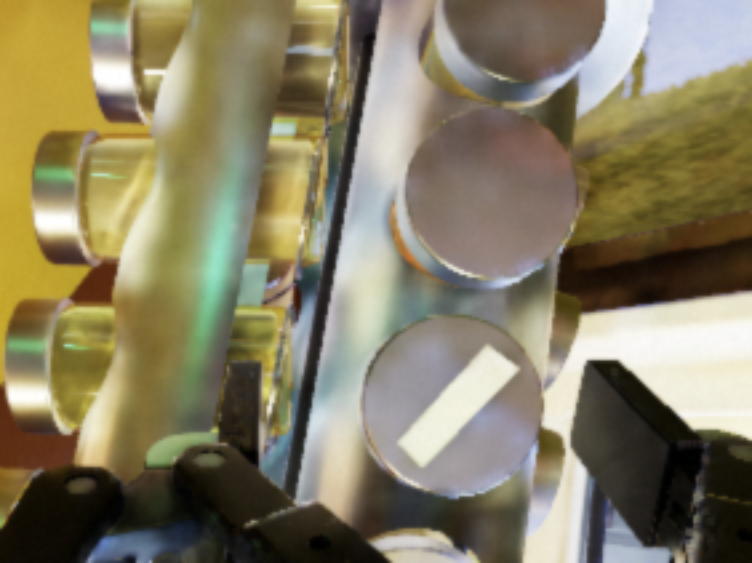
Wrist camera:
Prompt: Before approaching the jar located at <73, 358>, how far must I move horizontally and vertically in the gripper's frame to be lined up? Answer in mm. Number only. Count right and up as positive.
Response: -88, -17

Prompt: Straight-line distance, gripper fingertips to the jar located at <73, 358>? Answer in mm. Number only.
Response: 107

